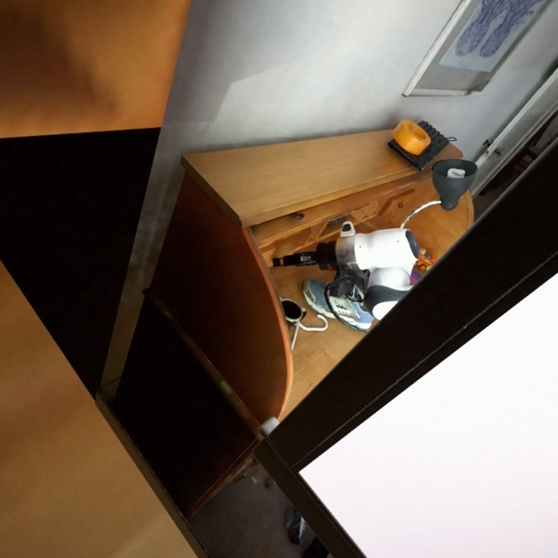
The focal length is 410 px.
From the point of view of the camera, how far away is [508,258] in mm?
459

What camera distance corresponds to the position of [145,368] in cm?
127.2

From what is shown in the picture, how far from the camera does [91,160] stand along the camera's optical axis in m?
2.46

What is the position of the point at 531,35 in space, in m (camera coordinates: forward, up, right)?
(1.923, 1.145, 1.186)

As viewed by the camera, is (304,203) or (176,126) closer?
(176,126)

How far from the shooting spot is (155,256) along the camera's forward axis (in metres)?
1.10

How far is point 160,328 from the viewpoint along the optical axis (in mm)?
1123

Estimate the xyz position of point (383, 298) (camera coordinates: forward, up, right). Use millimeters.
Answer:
(909, -44, 233)

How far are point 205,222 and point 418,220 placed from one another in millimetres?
1237

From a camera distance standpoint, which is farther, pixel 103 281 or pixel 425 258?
pixel 103 281

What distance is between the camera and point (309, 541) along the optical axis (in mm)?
1551

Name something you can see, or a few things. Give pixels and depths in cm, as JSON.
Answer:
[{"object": "desk lamp", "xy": [455, 181], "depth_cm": 119.5}, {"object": "orange tape roll", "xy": [413, 144], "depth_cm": 131.2}, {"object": "black keyboard", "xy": [425, 158], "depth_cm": 136.6}]

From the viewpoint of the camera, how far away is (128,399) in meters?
1.45

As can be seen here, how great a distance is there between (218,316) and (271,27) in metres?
0.60

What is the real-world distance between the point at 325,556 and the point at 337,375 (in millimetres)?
1107

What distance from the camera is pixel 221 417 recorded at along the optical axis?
1061 mm

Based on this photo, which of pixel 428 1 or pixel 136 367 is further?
pixel 136 367

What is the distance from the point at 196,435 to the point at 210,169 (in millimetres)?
770
